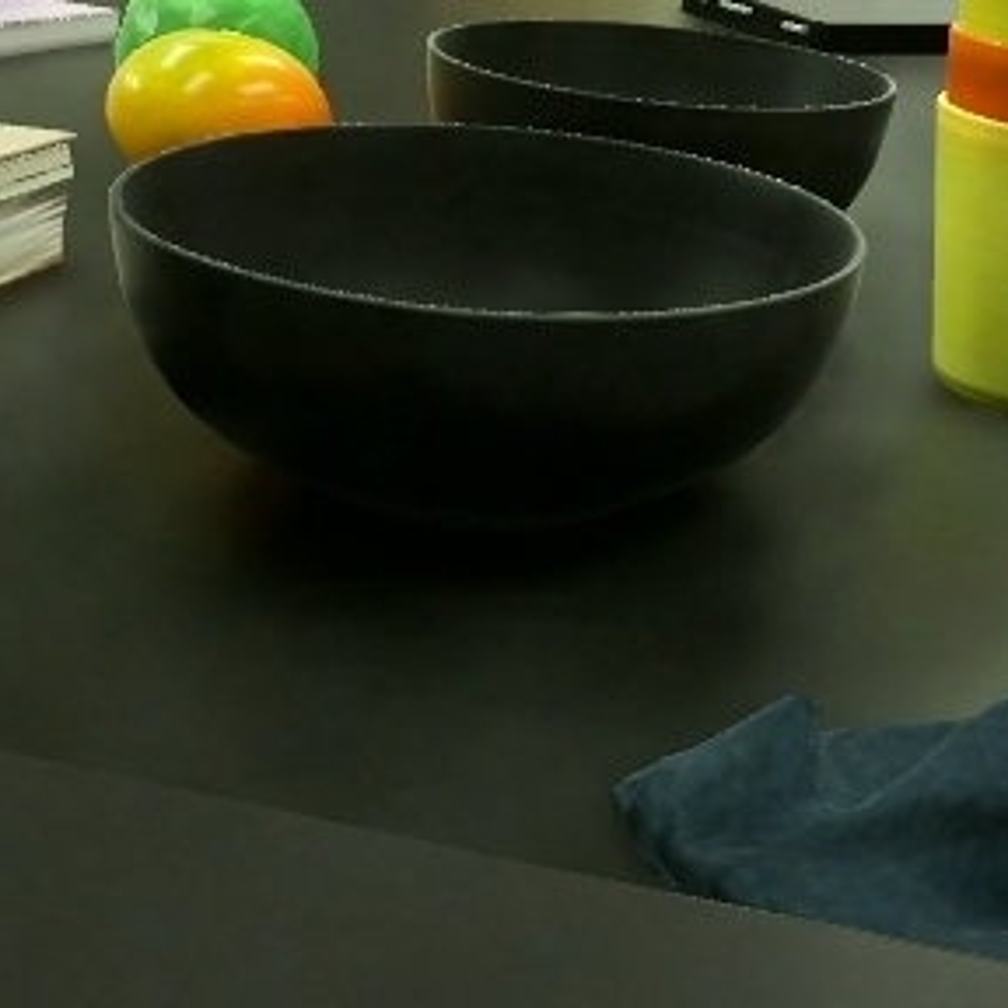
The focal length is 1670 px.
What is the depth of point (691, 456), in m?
0.35
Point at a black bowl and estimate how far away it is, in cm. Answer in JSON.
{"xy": [617, 327], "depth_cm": 31.7}
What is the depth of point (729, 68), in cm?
67.7
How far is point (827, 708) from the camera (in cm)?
32.3
